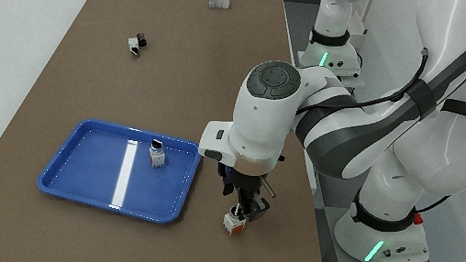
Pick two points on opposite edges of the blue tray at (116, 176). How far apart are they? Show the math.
Real span ≈ 33.1 cm
Edge pixels: (57, 151), (189, 185)
Apparent span = √((189 − 57)² + (185 − 151)²) = 136 px
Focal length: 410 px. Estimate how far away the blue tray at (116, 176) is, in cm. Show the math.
Distance = focal length × real span ÷ apparent span = 410 × 33.1 ÷ 136 = 99.8 cm
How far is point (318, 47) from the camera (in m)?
1.514
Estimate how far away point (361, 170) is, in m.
0.575
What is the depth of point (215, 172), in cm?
101.1
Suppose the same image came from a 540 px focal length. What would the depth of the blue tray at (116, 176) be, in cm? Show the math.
Distance = focal length × real span ÷ apparent span = 540 × 33.1 ÷ 136 = 131.4 cm
